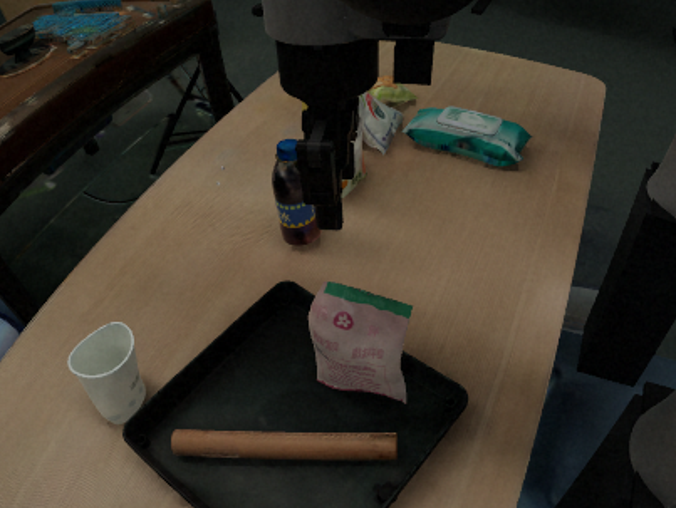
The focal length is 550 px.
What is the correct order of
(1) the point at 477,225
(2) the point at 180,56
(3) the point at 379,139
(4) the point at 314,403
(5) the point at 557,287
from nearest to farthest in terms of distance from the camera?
(4) the point at 314,403, (5) the point at 557,287, (1) the point at 477,225, (3) the point at 379,139, (2) the point at 180,56

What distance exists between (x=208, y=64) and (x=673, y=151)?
151.5 centimetres

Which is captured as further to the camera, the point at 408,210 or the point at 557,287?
the point at 408,210

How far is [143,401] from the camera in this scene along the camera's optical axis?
618mm

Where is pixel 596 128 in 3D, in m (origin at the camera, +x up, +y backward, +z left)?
(0.259, -0.976, -0.493)

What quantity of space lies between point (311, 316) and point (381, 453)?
15.4 cm

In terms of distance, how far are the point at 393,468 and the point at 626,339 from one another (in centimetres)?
70.4

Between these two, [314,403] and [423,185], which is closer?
[314,403]

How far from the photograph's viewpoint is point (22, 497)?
0.535m

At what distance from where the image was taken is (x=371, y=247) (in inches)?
30.28

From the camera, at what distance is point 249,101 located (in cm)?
110.7

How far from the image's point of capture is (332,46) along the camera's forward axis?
0.355m

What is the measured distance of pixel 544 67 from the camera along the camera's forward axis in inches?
45.99

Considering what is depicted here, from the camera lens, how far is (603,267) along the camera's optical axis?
5.486ft

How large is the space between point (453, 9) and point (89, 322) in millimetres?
658

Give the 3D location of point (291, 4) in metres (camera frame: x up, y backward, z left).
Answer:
(0.161, -0.332, 0.034)

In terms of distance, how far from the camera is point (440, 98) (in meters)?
1.066

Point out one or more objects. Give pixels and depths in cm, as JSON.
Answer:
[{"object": "teal wet wipes pack", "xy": [455, 131], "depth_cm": 88.7}, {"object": "wooden rolling pin", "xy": [364, 450], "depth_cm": 52.2}]
